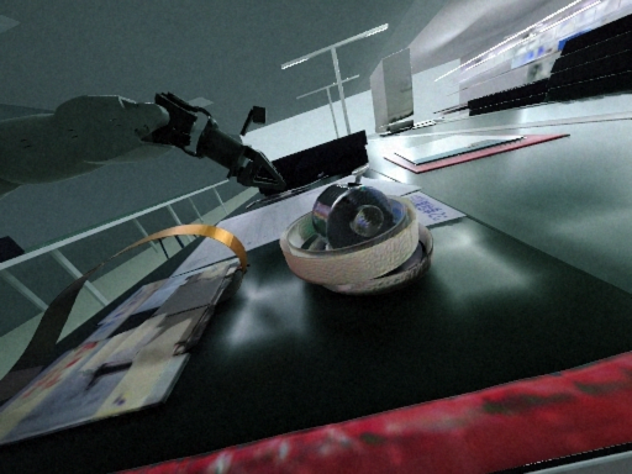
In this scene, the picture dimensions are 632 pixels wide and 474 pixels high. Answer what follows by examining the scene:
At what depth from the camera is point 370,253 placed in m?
0.091

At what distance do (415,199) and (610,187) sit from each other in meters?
0.126

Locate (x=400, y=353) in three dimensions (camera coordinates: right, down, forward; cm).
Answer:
(3.3, 4.5, 7.5)

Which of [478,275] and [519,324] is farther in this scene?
[478,275]

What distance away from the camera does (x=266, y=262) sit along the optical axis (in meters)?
0.177

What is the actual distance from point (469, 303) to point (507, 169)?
23.3 centimetres

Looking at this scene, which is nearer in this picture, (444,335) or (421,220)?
(444,335)

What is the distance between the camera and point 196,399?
0.082 metres

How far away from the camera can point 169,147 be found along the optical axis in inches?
14.97

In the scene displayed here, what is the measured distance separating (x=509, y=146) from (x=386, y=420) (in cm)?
40.7

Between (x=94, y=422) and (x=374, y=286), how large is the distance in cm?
14.2

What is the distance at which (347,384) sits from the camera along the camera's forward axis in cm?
7.1

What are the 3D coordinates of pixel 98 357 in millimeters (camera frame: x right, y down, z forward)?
(-134, 74, 118)

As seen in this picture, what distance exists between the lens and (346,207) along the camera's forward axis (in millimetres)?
114

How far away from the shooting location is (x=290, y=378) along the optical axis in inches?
3.10

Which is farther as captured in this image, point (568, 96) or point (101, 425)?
point (568, 96)

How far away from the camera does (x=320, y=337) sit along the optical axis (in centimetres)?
9.1
